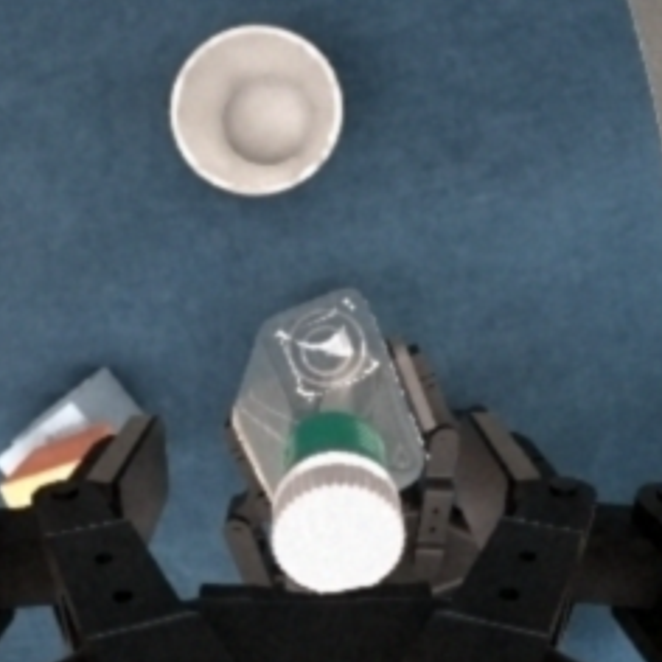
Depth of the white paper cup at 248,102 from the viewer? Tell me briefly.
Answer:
About 35.3 centimetres from the camera.
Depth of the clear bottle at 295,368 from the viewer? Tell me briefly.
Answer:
About 24.0 centimetres from the camera.
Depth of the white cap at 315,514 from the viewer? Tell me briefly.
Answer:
About 17.2 centimetres from the camera.
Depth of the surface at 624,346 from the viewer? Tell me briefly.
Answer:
About 40.2 centimetres from the camera.
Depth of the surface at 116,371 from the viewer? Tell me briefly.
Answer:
About 39.5 centimetres from the camera.
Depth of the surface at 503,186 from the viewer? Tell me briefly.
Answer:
About 37.5 centimetres from the camera.
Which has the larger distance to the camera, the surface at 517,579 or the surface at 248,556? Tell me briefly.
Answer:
The surface at 248,556, by depth.
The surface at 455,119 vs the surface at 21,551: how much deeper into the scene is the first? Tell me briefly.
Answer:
Roughly 26.7 centimetres.
